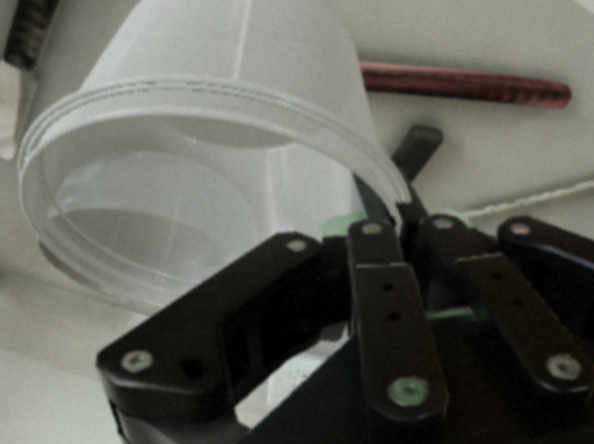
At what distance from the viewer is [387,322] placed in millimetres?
91

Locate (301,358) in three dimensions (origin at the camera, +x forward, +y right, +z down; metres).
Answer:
(0.786, 0.007, 0.203)

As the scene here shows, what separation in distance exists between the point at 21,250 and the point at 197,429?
0.57 metres

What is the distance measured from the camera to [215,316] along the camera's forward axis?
0.329 feet

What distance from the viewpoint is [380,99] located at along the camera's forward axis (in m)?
0.33

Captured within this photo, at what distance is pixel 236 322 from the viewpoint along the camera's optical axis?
0.344 feet

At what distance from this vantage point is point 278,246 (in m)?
0.12

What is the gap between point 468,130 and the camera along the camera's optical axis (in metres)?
0.36

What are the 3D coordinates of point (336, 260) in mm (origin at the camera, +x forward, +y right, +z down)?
(127, 9, 9)

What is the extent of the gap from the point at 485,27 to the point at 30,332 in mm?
613

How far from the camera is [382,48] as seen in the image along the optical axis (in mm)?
297

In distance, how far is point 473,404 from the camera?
0.08m
